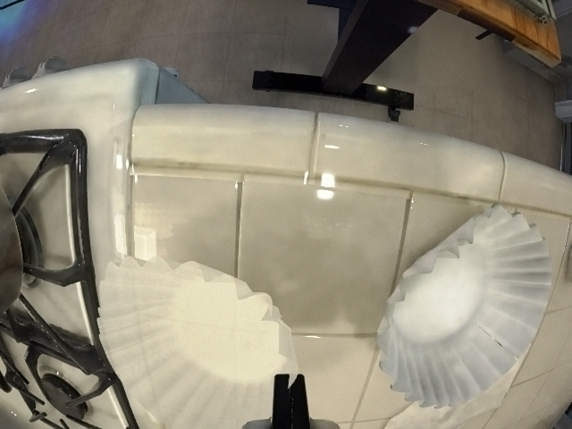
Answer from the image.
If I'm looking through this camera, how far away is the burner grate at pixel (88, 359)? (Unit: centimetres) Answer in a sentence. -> The burner grate at pixel (88, 359) lies at roughly 18.8 cm from the camera.
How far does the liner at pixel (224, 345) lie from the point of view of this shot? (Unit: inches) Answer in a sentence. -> In this image, the depth of the liner at pixel (224, 345) is roughly 6.8 in.
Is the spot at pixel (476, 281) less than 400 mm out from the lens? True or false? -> True
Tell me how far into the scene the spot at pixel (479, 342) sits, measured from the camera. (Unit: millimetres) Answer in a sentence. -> The spot at pixel (479, 342) lies at roughly 167 mm from the camera.
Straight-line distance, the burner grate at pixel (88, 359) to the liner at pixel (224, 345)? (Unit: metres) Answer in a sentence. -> The burner grate at pixel (88, 359) and the liner at pixel (224, 345) sit about 0.155 m from each other.
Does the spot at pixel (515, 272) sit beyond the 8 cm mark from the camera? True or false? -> True
